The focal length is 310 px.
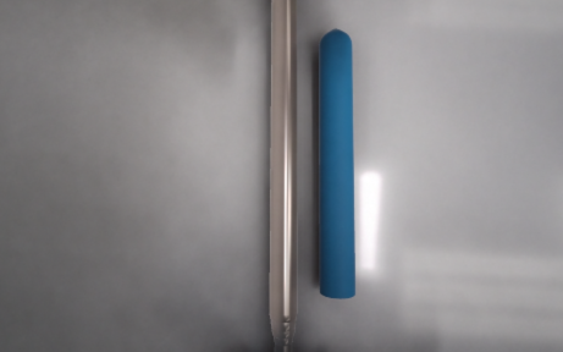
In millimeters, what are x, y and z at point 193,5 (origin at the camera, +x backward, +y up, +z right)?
(-121, 68, -35)

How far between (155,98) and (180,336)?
8.9 cm

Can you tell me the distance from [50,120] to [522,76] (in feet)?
0.603

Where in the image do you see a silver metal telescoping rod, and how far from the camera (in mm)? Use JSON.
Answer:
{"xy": [285, 87], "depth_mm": 108}

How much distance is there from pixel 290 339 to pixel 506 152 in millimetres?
105

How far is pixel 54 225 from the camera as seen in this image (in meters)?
0.116

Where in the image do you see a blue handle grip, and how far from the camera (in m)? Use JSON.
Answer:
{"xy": [341, 166], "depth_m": 0.103}

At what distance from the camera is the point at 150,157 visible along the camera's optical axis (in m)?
0.117

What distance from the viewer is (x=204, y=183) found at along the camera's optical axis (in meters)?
0.116

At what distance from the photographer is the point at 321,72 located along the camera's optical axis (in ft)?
0.356

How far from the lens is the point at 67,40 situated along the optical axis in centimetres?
12.1

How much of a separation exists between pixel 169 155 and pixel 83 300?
0.198ft

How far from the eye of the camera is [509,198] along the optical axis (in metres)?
0.114

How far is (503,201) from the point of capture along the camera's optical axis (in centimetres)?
11.4

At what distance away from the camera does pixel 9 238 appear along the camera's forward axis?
11.6cm

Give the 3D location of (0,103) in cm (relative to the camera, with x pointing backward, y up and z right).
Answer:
(-12.0, 2.8, -10.8)
